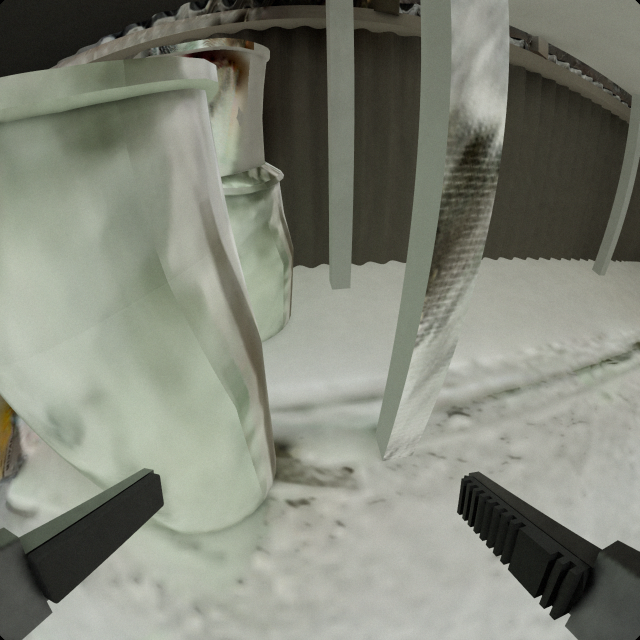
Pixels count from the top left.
Find how much the surface at (241, 362) is above or below the end effector axis, per the wrist camera. A rough figure will do.
A correction of 0.03 meters up.

How far must the fingertips go to be at the surface at (144, 172)? A rough figure will do.
It's 0.17 meters.

How big is the gap between the gripper tips and the surface at (168, 429)? A rough figure will do.
0.16 meters in a straight line.

Suppose you drive the end effector forward by 0.1 meters. Would you still come up short of the surface at (241, 362)? True or false?
True

From the wrist camera, does the surface at (241, 362) show up left or right of the gripper?
Should be left.

